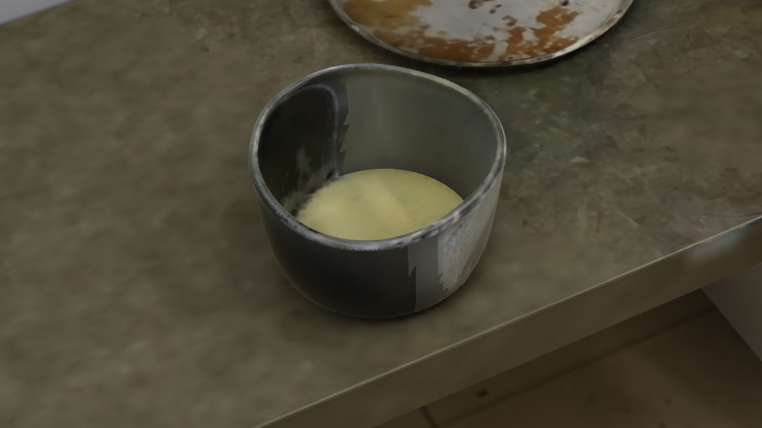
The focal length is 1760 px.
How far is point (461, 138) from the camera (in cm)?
160.0
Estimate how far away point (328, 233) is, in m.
1.605
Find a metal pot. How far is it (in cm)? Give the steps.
Location: (352, 226)
Endpoints: (345, 314), (394, 66)
Size in pixels = sqrt((394 - 345)^2 + (314 - 66)^2) = 253 px
True size ≈ 23.5 cm
Depth = focal length * true size / size in pixels = 1760 * 23.5 / 253 = 163.5 cm
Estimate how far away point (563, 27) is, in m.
1.799
